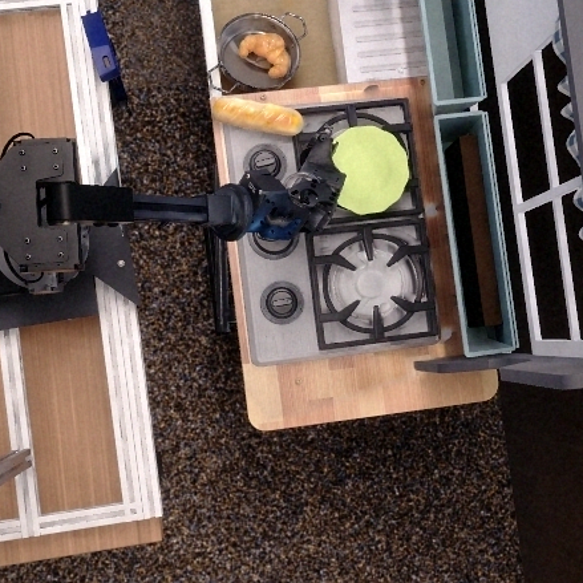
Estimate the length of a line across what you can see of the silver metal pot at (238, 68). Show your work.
Physical span ≈ 9.8 cm
Edges: (217, 54), (299, 51)
Span in pixels = sqrt((299 - 217)^2 + (54 - 51)^2) = 82 px
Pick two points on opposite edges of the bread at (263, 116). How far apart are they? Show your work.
Physical span ≈ 10.5 cm
Edges: (212, 107), (304, 124)
Span in pixels = sqrt((304 - 212)^2 + (124 - 107)^2) = 94 px
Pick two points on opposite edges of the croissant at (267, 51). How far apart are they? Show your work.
Physical span ≈ 6.1 cm
Edges: (246, 37), (289, 66)
Span in pixels = sqrt((289 - 246)^2 + (66 - 37)^2) = 52 px
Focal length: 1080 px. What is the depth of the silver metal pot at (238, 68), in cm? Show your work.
Depth = focal length * physical span / span in pixels = 1080 * 9.8 / 82 = 129.1 cm
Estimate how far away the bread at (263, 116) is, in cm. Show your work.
Depth = focal length * physical span / span in pixels = 1080 * 10.5 / 94 = 120.6 cm
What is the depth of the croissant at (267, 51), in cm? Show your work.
Depth = focal length * physical span / span in pixels = 1080 * 6.1 / 52 = 126.7 cm
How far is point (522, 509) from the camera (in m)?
1.73
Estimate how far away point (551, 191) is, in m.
0.92
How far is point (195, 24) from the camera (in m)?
1.77
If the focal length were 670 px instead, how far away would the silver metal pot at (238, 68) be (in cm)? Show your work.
Depth = focal length * physical span / span in pixels = 670 * 9.8 / 82 = 80.1 cm
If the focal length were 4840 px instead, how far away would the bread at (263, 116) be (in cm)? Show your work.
Depth = focal length * physical span / span in pixels = 4840 * 10.5 / 94 = 540.6 cm
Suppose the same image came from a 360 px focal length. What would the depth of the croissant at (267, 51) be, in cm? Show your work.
Depth = focal length * physical span / span in pixels = 360 * 6.1 / 52 = 42.2 cm
